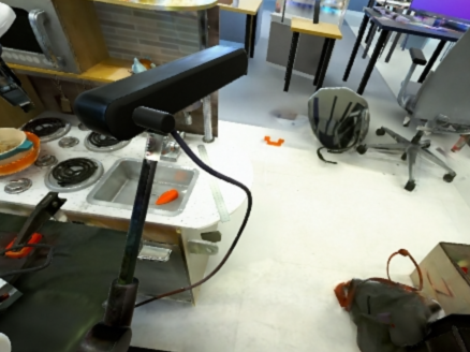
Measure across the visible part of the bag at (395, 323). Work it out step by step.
Real size: about 28.8 cm
Endpoints: (357, 343), (438, 302)
Size in the image = sqrt((438 - 357)^2 + (343 - 302)^2) = 91 px
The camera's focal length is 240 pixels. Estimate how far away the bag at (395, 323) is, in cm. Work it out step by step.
Distance from the camera = focal length * real size / size in the image = 240 * 28.8 / 91 = 76.0 cm
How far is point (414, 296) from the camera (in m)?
0.836
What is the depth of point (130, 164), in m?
0.757
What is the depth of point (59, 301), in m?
0.344
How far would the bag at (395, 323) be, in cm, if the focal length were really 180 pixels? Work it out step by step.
Distance from the camera = focal length * real size / size in the image = 180 * 28.8 / 91 = 57.0 cm
